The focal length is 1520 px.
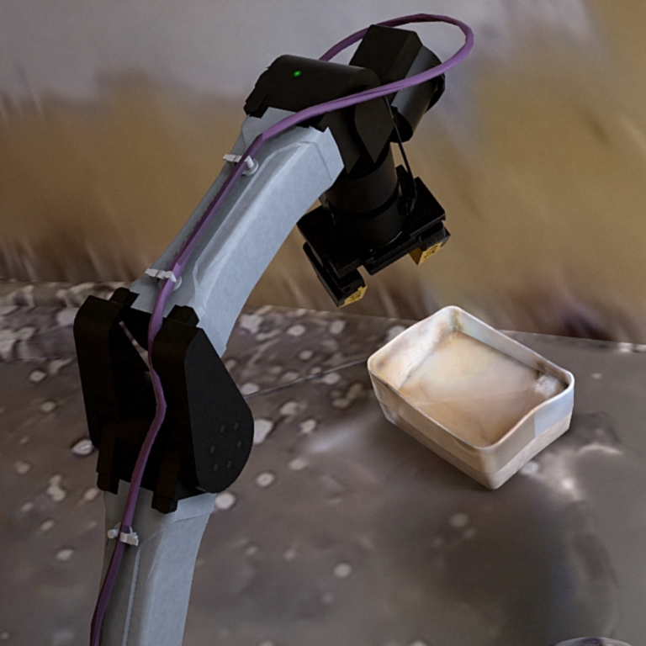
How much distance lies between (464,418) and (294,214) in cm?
43.0

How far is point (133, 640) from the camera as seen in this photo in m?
1.004

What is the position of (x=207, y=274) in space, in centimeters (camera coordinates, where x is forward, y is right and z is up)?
(96.3, -7.3, 3.1)

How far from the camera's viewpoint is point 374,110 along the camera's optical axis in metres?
1.054

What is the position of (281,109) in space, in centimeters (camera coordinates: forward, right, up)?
(103.1, -2.8, 14.4)

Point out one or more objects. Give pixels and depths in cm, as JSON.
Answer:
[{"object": "cream rectangular tub", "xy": [510, 414], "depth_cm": 137.4}, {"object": "long thin grey stick", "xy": [315, 374], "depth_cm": 151.9}]

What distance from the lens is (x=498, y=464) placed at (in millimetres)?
1332

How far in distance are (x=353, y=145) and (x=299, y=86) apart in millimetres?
56

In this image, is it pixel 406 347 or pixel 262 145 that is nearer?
pixel 262 145

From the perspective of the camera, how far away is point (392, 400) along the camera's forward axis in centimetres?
140.1

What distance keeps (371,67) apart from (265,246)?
0.611 feet

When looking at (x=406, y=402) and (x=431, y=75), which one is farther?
(x=406, y=402)

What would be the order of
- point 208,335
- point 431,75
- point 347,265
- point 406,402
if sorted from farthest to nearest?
point 406,402
point 347,265
point 431,75
point 208,335

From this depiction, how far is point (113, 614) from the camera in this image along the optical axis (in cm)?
100.9

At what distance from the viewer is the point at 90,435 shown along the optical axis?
1008 mm

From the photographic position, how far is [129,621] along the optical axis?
1.004 metres

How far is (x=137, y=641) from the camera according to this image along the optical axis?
39.49 inches

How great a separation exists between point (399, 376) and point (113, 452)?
50.2 cm
